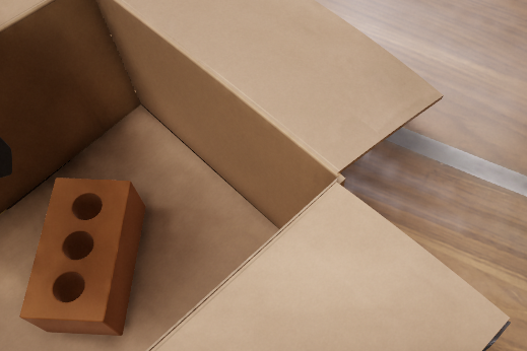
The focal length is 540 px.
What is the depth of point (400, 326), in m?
0.22
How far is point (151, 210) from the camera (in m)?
0.41
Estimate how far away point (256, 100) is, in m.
0.29
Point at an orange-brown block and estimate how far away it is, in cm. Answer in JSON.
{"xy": [82, 256], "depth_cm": 38.1}
